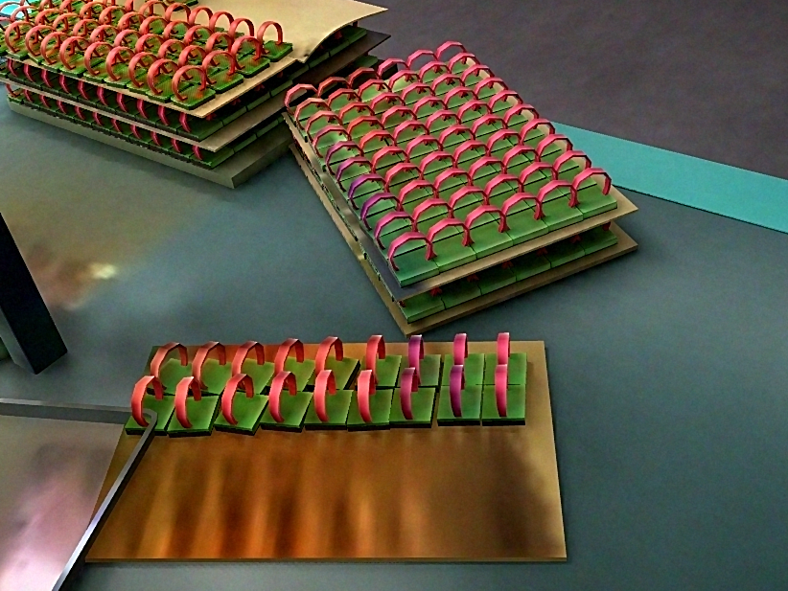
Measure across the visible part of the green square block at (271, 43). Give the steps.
Actual size ≈ 5.3 cm
Opposite edges: (260, 25), (281, 58)
Apparent size = sqrt((281 - 260)^2 + (58 - 25)^2) = 39 px
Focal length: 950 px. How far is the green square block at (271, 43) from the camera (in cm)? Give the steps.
Distance from the camera = focal length * actual size / apparent size = 950 * 5.3 / 39 = 129.1 cm
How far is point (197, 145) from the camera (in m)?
1.279
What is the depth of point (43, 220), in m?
1.288
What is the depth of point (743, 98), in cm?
286.3
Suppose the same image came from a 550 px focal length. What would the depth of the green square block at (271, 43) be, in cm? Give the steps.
Distance from the camera = focal length * actual size / apparent size = 550 * 5.3 / 39 = 74.7 cm
